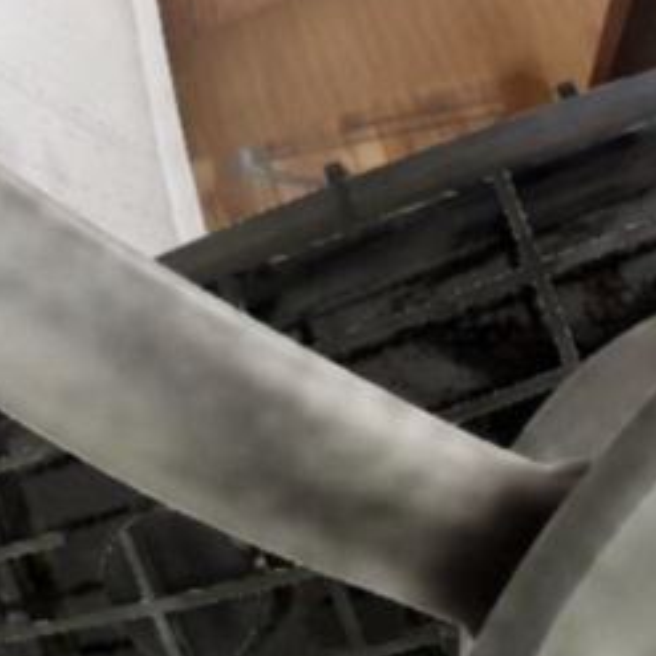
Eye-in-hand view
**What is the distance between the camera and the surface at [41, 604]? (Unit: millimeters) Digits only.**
442

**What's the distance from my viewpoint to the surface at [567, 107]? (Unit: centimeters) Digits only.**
30.5

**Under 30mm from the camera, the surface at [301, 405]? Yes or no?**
No

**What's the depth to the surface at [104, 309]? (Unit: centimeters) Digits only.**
6.5

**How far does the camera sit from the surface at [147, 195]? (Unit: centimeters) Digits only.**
118.7

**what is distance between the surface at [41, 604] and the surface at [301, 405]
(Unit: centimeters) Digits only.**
47.4

